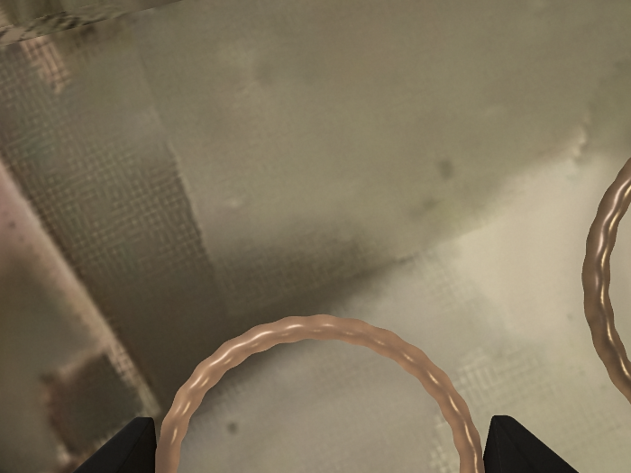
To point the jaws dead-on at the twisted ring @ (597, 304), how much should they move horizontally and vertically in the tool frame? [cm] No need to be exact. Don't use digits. Right five centimetres, then up two centimetres
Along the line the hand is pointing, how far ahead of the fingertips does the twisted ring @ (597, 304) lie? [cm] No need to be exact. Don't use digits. One centimetre
